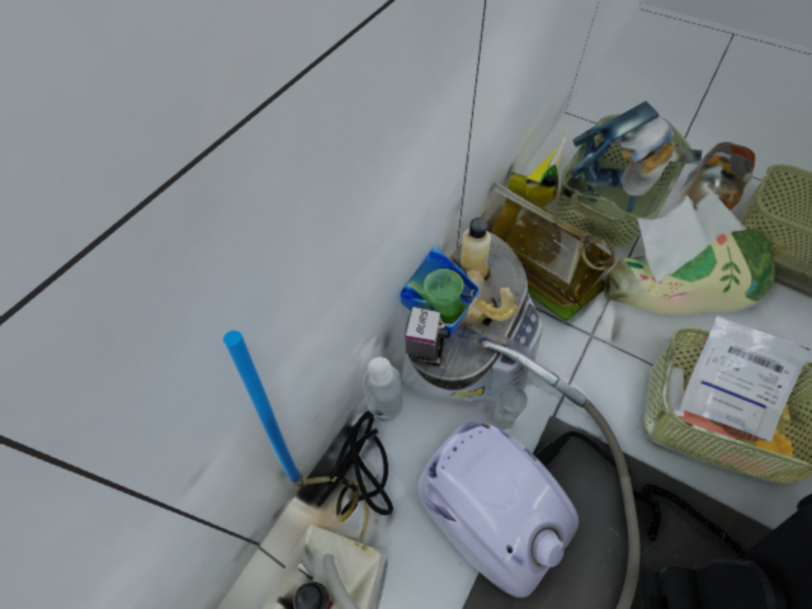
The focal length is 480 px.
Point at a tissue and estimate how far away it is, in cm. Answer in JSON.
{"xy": [692, 231], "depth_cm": 59.2}
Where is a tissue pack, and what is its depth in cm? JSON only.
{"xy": [702, 288], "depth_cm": 57.9}
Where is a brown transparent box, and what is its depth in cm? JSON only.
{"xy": [562, 258], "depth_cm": 58.9}
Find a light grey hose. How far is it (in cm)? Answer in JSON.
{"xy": [613, 445], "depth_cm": 52.2}
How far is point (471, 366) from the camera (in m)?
0.486
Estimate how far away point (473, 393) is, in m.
0.519
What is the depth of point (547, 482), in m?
0.454
